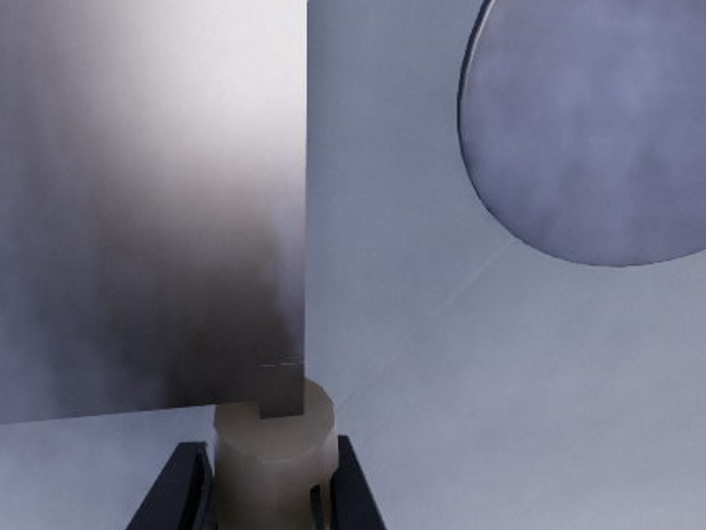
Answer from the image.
> Is it more than 4 cm from the camera to point <126, 205>? Reply YES or NO.
YES.
> From the viewpoint of this shot, is point <637, 446> under 35 cm away? Reply YES or NO.
YES.
> Estimate the distance from the camera to point <220, 273>. Round it.
9 cm.
> How much distance separates the camera from point <601, 395>? Round it.
17 cm.
